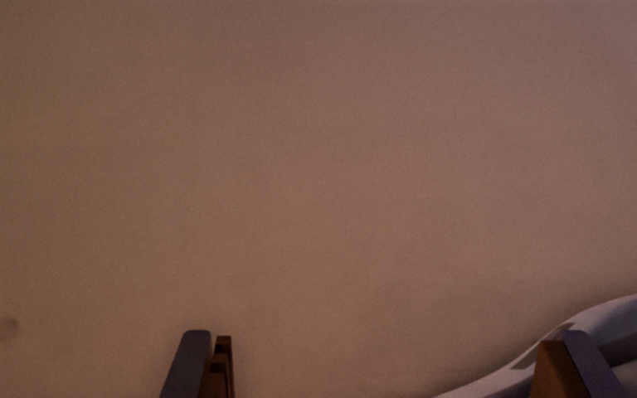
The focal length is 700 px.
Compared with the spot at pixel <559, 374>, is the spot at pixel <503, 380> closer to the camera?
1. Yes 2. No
2
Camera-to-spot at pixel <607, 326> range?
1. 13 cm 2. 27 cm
1
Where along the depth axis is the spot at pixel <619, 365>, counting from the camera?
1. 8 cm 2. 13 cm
2
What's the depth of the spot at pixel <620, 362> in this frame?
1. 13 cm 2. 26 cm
1
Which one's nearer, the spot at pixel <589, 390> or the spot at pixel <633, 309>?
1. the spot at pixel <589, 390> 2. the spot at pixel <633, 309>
1
